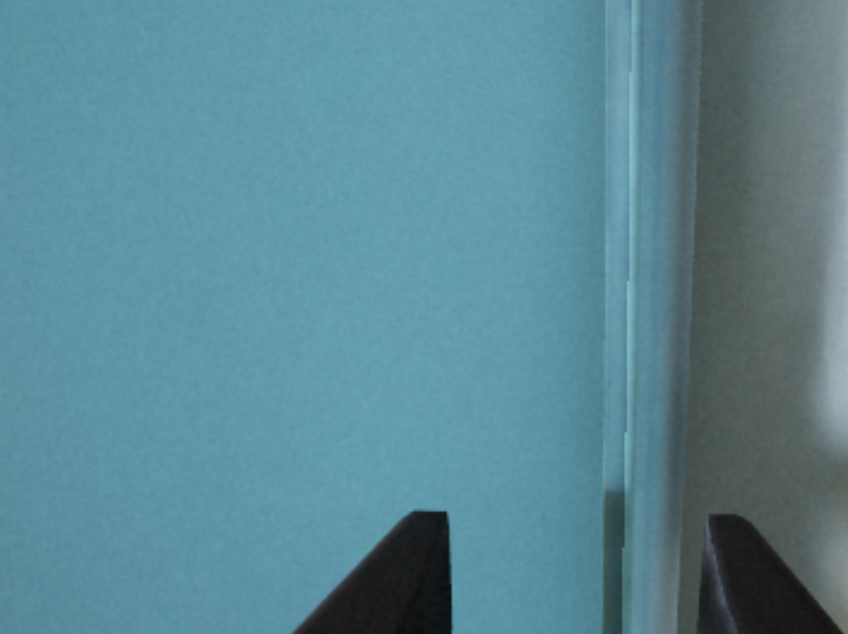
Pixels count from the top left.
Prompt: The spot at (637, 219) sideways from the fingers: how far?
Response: 0.005 m to the right

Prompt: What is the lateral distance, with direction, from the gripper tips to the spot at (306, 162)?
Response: 0.028 m to the left

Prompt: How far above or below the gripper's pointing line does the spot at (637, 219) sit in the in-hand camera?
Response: 0.028 m up

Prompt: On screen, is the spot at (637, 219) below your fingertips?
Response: no

